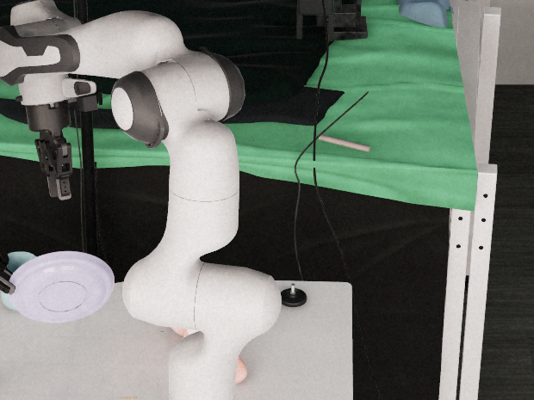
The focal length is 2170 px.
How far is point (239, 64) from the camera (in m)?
4.765
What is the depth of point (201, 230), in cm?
336.4
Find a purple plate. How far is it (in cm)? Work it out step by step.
Location: (86, 284)
Edges: (15, 287), (113, 287)
Apparent span = 113 - 15 = 98 px
Real span ≈ 17.8 cm
Distance = focal length · real span / apparent span = 2170 · 17.8 / 98 = 394.1 cm
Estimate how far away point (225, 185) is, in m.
3.339
